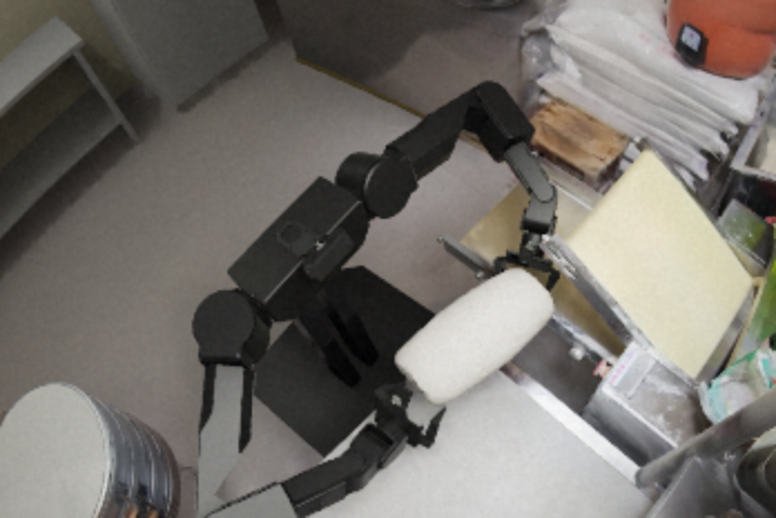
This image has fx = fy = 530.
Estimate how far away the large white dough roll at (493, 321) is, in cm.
106.7
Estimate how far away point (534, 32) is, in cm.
183.7
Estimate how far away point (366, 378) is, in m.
1.73
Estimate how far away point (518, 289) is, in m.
1.07
